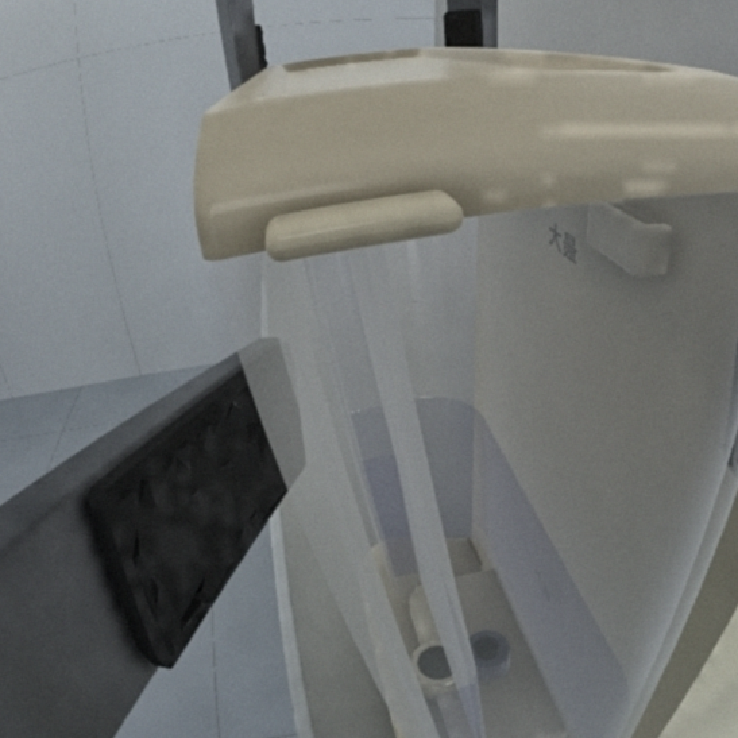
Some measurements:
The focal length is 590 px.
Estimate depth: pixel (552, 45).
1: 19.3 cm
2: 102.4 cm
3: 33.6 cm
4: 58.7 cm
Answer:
2
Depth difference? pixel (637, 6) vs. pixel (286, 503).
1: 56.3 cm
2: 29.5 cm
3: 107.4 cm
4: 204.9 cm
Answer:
2
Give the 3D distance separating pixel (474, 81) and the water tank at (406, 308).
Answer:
2.0 cm
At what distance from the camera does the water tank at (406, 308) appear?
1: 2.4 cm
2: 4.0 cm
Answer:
2
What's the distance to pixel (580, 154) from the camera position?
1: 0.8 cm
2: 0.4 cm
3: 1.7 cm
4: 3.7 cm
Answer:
4
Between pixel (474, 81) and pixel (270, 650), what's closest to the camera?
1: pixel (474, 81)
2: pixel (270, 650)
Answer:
1
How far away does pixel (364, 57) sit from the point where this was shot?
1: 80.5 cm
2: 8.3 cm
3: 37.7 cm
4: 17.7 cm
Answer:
4
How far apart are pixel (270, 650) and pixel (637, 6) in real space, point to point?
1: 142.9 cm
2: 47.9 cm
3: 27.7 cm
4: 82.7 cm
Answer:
1
